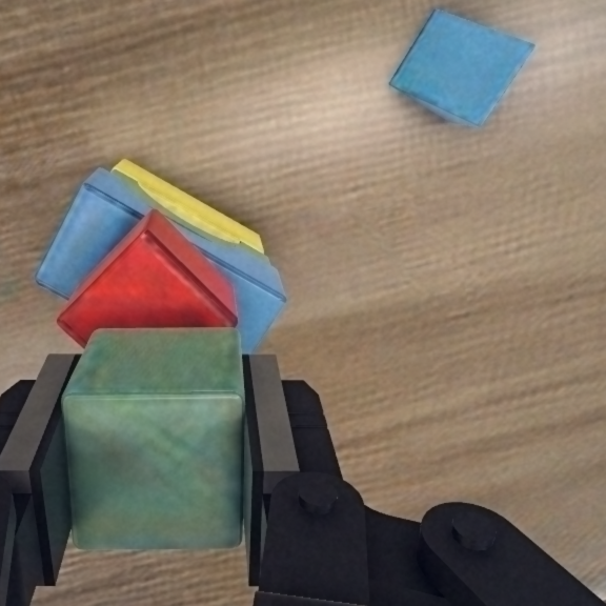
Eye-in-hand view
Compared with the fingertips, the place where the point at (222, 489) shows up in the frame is lower.
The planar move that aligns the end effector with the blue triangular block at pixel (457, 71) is 93 millimeters to the right and 48 millimeters up.
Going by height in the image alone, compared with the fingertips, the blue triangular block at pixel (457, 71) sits higher.
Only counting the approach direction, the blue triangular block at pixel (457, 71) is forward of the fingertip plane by 135 millimeters.
